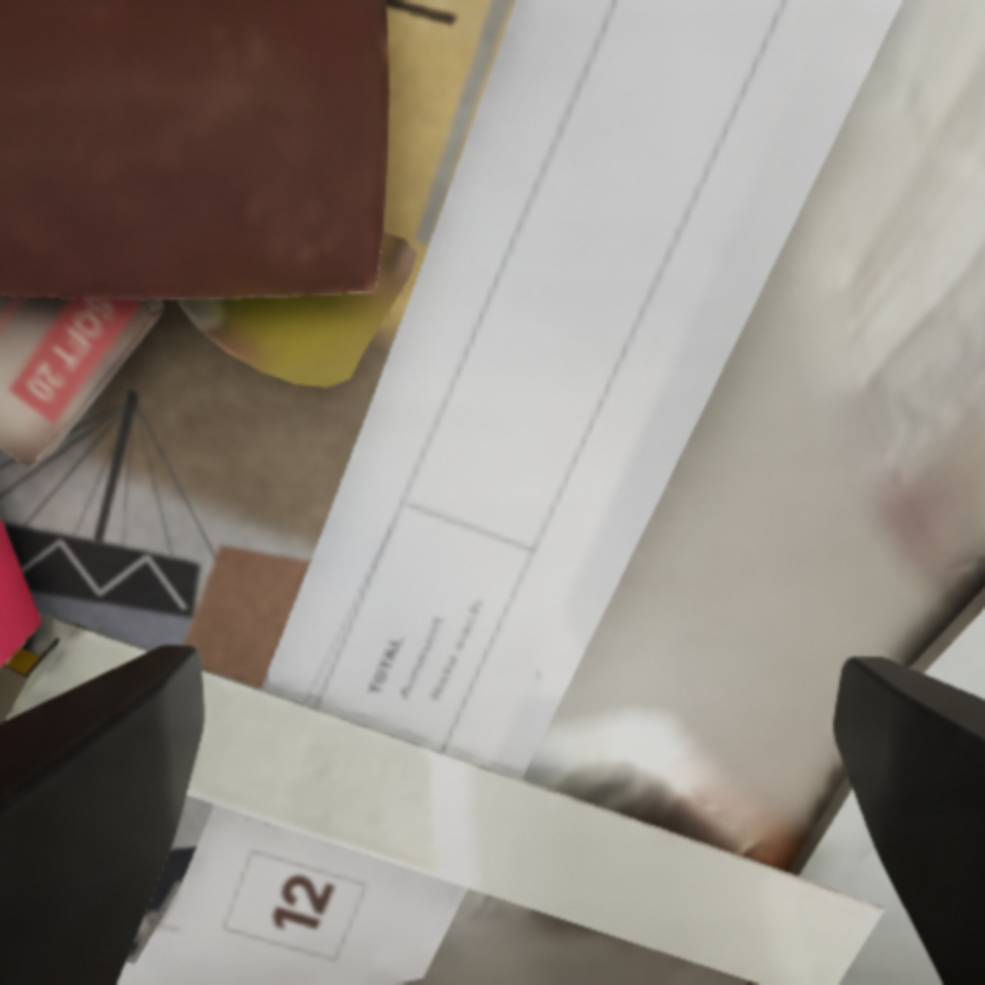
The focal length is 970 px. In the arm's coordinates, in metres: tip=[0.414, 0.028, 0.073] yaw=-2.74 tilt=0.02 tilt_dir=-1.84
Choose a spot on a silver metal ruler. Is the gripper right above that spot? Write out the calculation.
Silver metal ruler: pixel (319, 772)
Spot straight below the gripper: (495, 544)
Error right in the picture ~ -0.031 m
Error up in the picture ~ -0.041 m
Picture right, in the arm's axes = (cos(yaw), sin(yaw)) = (cos(-2.74), sin(-2.74)) = (-0.920, -0.391)
Picture up, in the arm's axes = (-sin(yaw), cos(yaw)) = (0.391, -0.920)
Move = error right * picture right + error up * picture up = -0.031 * (-0.920, -0.391) + (-0.041) * (0.391, -0.920) = (0.012, 0.050) m
New position = tip + move = (0.414, 0.028) + (0.012, 0.050) = (0.426, 0.078) m
Distance to move = sqrt(0.012**2 + 0.050**2) = 0.051 m
Lined up (within 0.02 m)? 0.051 >= 0.02, so no
